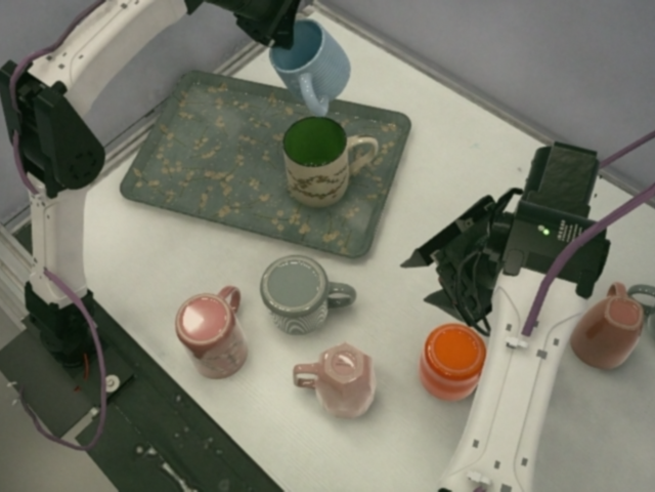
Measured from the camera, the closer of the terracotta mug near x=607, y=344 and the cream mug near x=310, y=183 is the terracotta mug.
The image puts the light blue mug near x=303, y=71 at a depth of 92.8 cm.
